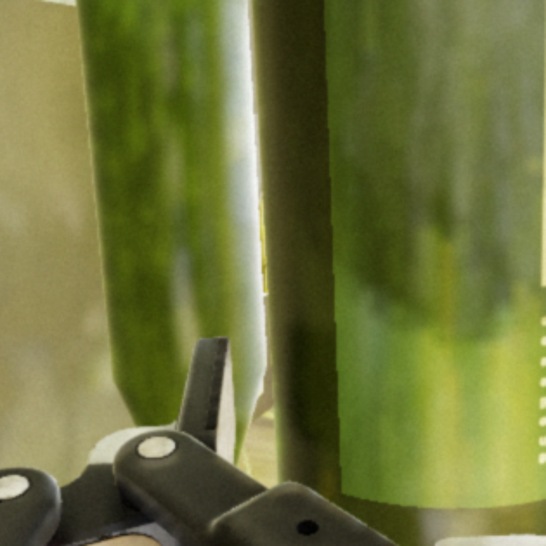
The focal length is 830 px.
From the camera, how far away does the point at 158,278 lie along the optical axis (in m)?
0.277

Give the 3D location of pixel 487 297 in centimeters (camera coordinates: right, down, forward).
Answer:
(3.3, 0.4, 12.6)

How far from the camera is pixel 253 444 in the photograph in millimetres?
569

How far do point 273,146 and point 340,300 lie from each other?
3.0cm

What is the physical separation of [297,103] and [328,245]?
0.023 metres

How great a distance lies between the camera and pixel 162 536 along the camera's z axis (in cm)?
10.8

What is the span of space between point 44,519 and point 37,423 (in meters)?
0.316

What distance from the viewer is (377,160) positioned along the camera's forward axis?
126 mm

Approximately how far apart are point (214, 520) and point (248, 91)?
0.212m

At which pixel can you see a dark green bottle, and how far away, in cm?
(158, 201), 27.2 cm

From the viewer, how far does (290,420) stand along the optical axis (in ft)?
0.491

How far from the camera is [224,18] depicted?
0.271m

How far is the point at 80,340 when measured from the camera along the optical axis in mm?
430

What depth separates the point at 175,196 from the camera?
272mm

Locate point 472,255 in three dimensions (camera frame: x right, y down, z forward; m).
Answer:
(0.030, -0.003, 0.124)
